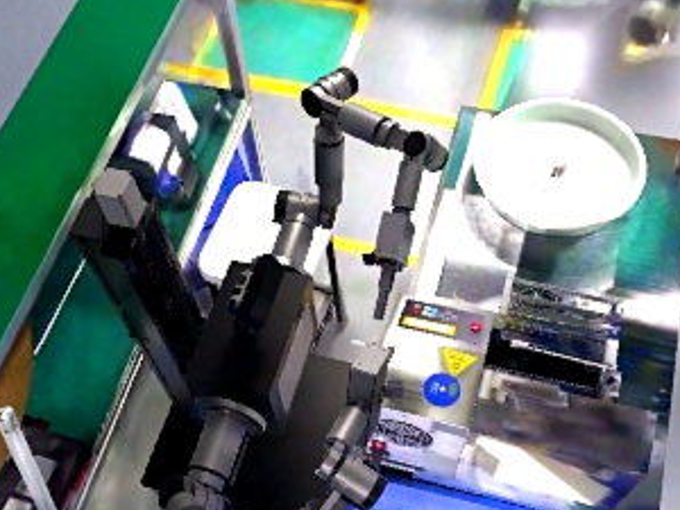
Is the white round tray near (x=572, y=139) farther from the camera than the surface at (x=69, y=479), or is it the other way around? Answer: the white round tray near (x=572, y=139)
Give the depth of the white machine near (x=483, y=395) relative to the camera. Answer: roughly 4.3 ft
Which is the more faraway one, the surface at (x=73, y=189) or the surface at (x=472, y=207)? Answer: the surface at (x=472, y=207)
